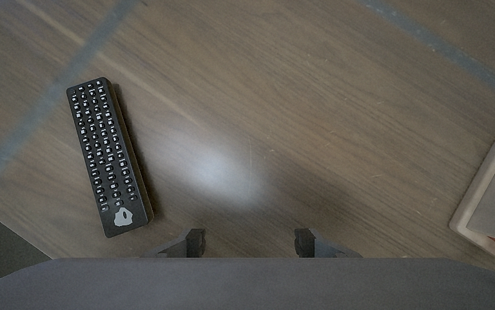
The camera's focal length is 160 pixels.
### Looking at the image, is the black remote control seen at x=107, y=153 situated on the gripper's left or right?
left

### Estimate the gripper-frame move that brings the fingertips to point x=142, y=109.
left 12.6 centimeters, up 11.6 centimeters and forward 6.6 centimeters

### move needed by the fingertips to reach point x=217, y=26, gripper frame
left 3.9 centimeters, up 21.9 centimeters and forward 7.6 centimeters

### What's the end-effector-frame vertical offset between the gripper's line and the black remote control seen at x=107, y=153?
up 6.4 centimeters

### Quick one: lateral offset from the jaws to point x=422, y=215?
right 20.4 centimeters

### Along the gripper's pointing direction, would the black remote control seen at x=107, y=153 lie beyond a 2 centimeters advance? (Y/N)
Y

